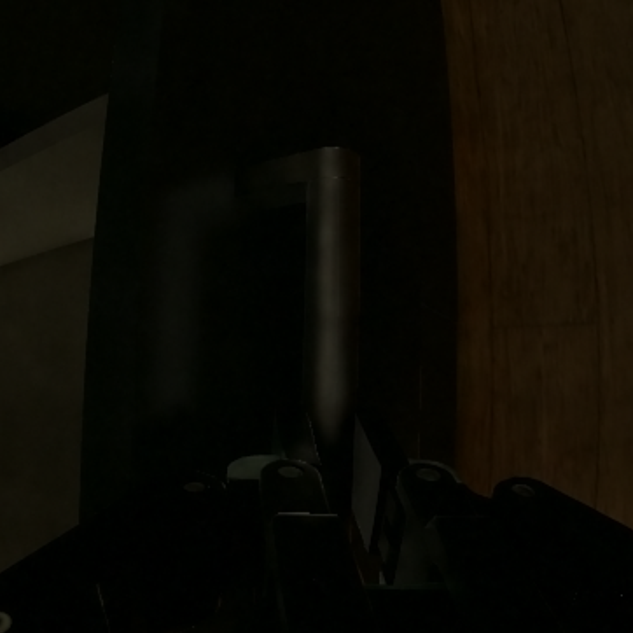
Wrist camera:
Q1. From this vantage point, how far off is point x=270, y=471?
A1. Around 12.3 centimetres.

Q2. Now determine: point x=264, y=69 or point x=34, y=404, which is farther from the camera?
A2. That would be point x=34, y=404.

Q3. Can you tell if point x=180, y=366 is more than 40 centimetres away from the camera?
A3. No

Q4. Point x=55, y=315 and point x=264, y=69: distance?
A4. The distance is about 22.3 centimetres.

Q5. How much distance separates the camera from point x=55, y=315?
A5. Depth: 36.8 centimetres.

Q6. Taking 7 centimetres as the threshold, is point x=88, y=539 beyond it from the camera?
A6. Yes

